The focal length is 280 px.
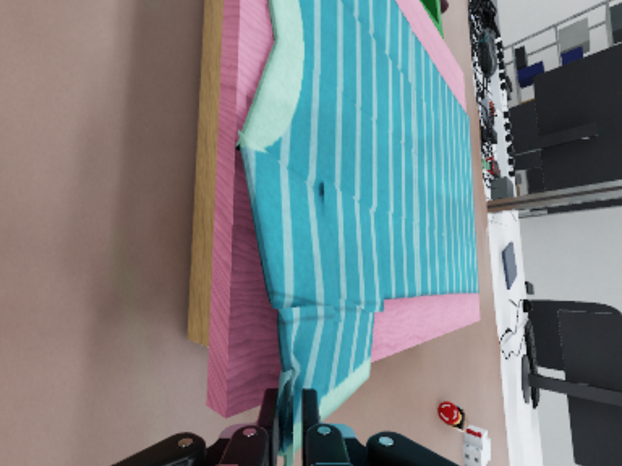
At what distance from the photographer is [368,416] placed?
378 millimetres

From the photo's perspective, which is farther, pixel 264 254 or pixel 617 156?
pixel 617 156

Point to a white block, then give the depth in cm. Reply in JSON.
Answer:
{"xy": [478, 460], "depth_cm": 59.5}

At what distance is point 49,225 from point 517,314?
152.8 centimetres

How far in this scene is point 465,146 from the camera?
0.48m

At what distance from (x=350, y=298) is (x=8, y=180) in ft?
0.70

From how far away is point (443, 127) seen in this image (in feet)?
1.33

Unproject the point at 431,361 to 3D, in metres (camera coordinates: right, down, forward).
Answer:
(0.228, 0.247, 0.544)

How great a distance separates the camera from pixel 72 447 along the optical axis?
15.9 centimetres

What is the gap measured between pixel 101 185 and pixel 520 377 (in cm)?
153.8

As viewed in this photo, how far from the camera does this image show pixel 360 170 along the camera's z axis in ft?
0.77

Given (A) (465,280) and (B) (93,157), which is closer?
(B) (93,157)

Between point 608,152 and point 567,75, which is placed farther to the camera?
point 567,75

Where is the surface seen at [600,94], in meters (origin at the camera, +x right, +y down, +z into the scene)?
(1.096, -0.524, 1.147)

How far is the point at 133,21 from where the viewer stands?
0.21 meters

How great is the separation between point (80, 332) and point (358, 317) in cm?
17.8

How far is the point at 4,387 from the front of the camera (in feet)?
0.47

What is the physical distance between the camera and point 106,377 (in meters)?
0.17
